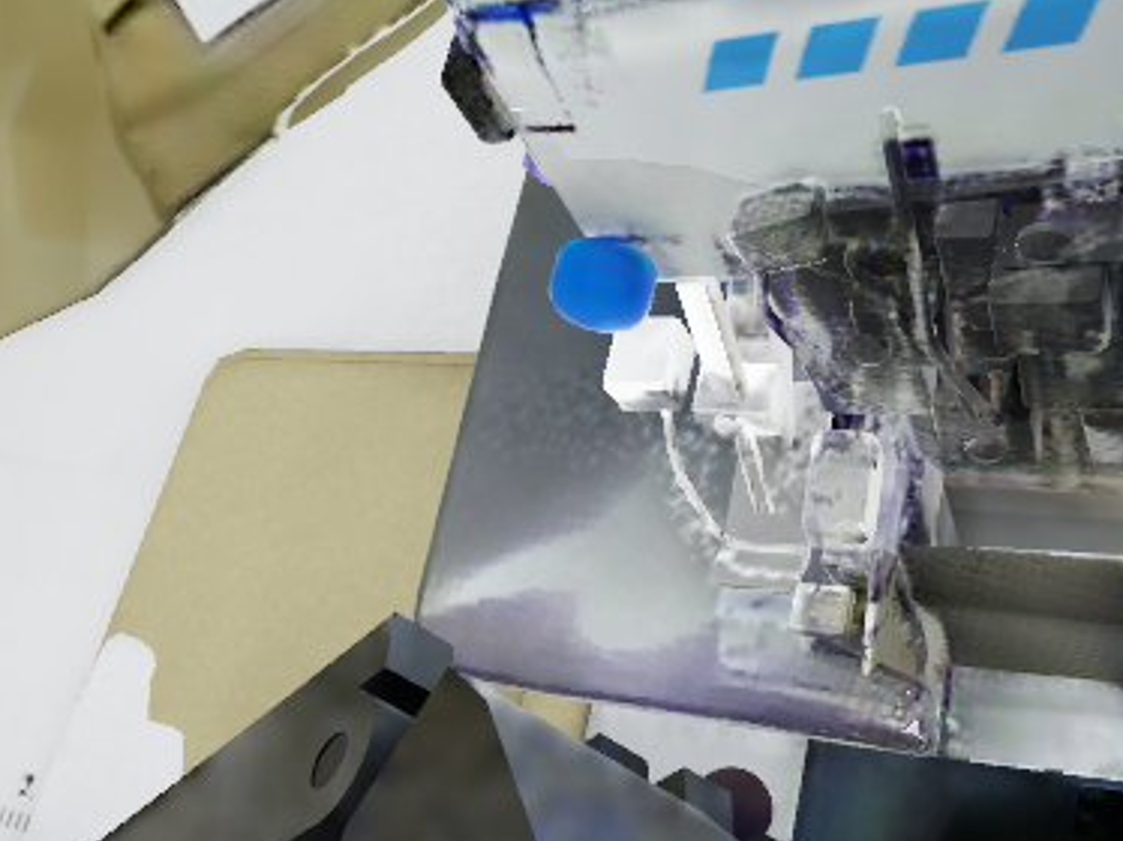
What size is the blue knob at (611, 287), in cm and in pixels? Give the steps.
Real span ≈ 1.5 cm
Edges: (552, 273), (651, 297)
Apparent span = √((651 - 552)² + (297 - 273)²) = 102 px
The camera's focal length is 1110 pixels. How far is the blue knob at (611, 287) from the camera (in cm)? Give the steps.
Distance from the camera = focal length × real span / apparent span = 1110 × 1.5 / 102 = 16.3 cm
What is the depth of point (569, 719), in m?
0.33
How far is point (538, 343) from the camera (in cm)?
26.3
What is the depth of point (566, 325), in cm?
26.1
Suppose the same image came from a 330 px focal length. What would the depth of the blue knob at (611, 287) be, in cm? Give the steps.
Distance from the camera = focal length × real span / apparent span = 330 × 1.5 / 102 = 4.9 cm
